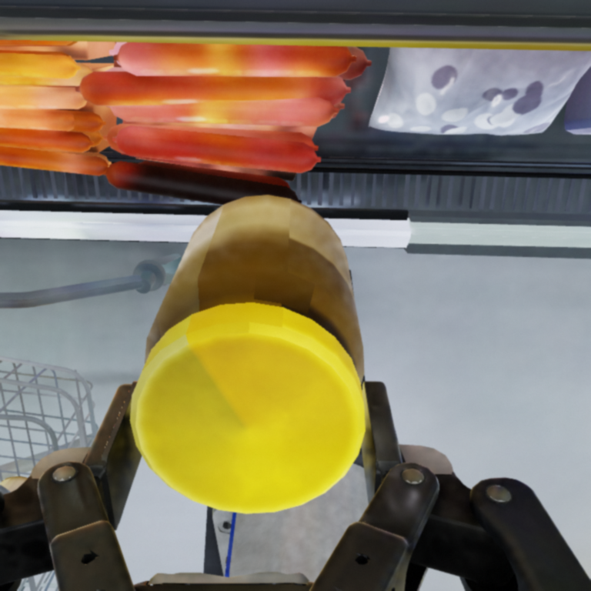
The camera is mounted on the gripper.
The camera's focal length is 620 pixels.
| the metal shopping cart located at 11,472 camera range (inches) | 32 |
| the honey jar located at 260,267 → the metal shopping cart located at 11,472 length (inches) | 31 |
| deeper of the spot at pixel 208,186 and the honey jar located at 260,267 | spot at pixel 208,186 |
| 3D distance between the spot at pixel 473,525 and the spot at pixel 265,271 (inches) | 3 |
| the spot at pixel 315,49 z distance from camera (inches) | 19 |
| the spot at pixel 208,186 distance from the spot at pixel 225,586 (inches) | 19 |
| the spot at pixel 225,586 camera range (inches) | 5 |
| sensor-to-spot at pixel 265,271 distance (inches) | 7 |
